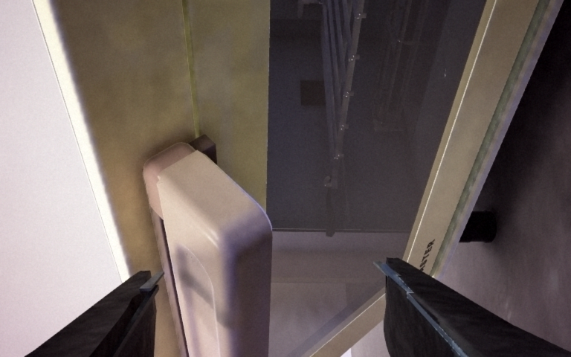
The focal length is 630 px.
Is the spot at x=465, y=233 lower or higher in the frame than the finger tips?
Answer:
Higher.
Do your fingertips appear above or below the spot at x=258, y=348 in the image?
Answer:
Above.
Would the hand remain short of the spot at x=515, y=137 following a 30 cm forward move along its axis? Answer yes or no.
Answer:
No.
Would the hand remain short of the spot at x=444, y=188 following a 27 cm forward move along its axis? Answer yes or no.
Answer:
No.
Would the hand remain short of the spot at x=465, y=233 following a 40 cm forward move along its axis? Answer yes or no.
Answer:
No.
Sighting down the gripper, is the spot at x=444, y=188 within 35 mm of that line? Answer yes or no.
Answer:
No.
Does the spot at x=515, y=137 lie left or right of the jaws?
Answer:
right
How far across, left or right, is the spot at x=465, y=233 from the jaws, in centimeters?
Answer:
11.3 right
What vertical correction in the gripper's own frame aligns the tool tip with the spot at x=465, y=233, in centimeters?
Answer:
8.3 down
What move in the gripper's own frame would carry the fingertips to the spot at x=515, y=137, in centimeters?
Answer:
13.2 right, 2.8 down, 18.0 forward
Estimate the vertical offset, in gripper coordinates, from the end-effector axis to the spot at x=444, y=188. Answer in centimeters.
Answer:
2.9 down
